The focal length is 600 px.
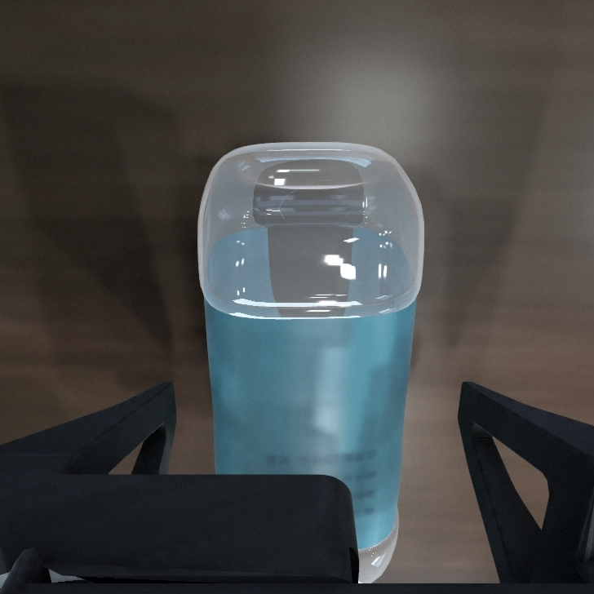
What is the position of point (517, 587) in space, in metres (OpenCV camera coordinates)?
(0.032, 0.042, 0.086)

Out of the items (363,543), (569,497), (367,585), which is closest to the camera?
(367,585)

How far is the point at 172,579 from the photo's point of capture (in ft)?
0.284

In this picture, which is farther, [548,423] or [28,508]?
[548,423]

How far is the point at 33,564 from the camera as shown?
0.090 metres

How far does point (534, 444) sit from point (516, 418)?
0.010 m

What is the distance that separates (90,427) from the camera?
0.428 feet

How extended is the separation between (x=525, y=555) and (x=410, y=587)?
80 mm

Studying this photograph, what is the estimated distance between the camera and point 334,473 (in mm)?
153

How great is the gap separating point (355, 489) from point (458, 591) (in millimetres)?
72

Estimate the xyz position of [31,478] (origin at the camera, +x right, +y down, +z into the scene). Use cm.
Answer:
(-4.7, 3.2, 10.5)

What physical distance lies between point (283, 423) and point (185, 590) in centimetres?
6.2

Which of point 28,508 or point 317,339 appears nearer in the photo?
point 28,508

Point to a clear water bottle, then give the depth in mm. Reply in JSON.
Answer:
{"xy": [285, 398], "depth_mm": 141}

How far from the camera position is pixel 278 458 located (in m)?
0.150

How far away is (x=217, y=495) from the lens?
10.3 centimetres

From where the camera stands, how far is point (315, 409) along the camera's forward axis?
14.3 cm

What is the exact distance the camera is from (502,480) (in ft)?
0.539
